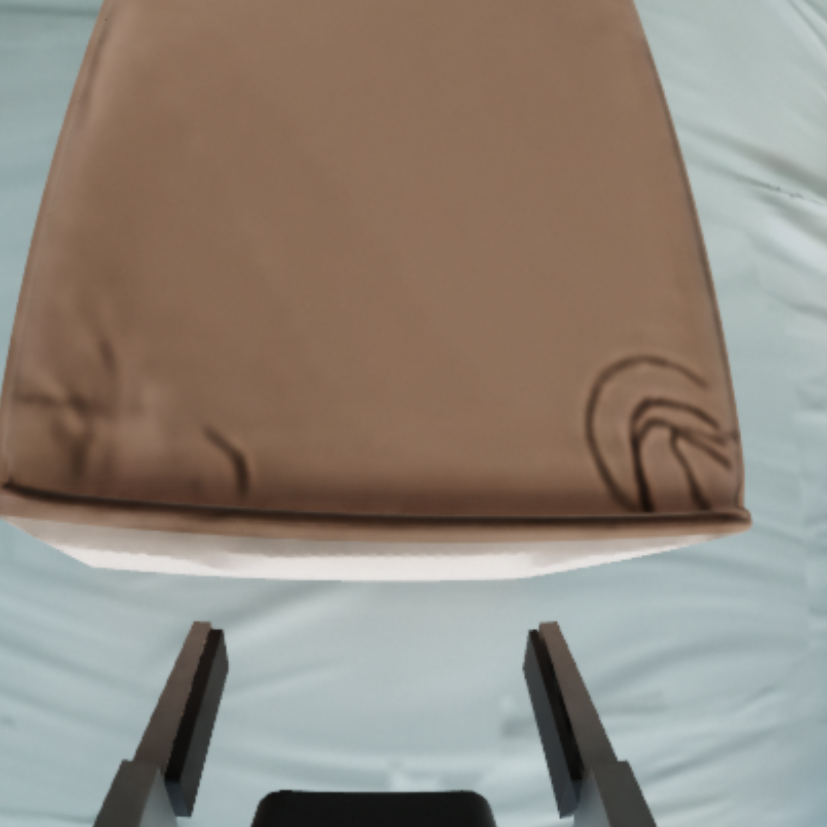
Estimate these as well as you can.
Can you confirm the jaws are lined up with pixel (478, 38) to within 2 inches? no
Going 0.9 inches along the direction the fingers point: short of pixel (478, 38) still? yes
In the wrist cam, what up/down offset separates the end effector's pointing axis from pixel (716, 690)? 3.4 inches down
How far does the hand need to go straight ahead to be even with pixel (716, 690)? 2.4 inches
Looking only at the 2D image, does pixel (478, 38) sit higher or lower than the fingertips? higher
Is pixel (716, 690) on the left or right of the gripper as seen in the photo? right
